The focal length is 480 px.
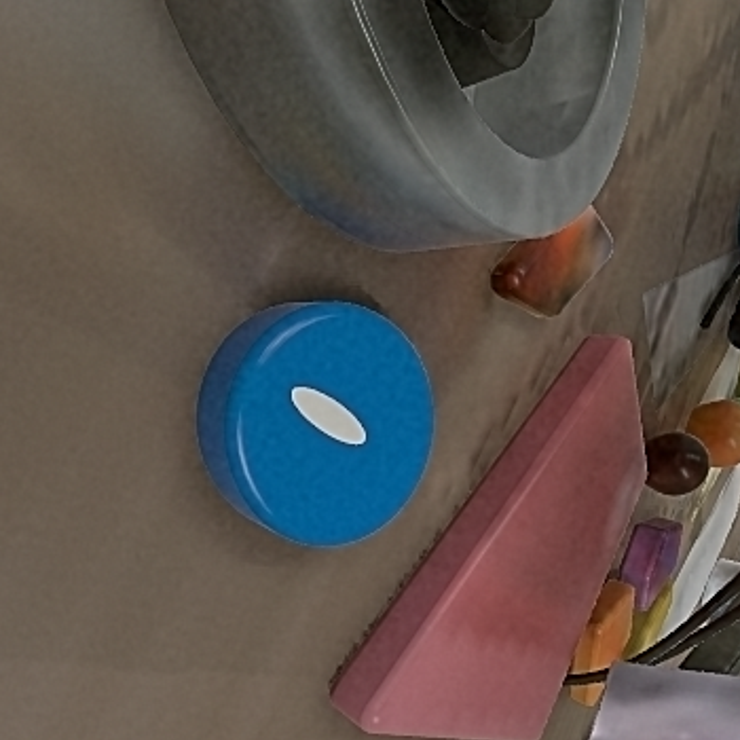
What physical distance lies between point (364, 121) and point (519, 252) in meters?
0.098

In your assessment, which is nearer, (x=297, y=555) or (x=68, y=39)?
(x=68, y=39)

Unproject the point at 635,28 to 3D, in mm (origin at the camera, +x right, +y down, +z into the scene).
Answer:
(74, -82, 144)

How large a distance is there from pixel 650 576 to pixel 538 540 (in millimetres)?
181

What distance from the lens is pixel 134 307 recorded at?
0.119m

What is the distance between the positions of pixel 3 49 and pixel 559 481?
183 mm

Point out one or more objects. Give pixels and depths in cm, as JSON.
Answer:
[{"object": "blue tin", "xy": [322, 442], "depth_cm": 12.0}, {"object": "orange ball", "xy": [734, 421], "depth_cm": 33.2}, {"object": "pink wedge", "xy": [527, 612], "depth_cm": 17.8}, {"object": "plum", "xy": [675, 464], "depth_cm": 28.0}]

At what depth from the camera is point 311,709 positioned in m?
0.142

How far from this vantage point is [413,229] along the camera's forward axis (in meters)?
0.127

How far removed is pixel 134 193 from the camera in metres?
0.120

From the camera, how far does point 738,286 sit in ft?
1.338

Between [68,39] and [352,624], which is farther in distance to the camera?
[352,624]

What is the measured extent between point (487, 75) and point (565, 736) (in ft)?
1.245

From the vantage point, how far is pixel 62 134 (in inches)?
4.48

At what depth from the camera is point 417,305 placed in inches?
6.58

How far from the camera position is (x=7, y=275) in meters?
0.107

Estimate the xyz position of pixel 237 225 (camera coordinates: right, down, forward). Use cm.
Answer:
(-2.5, -2.6, 13.2)
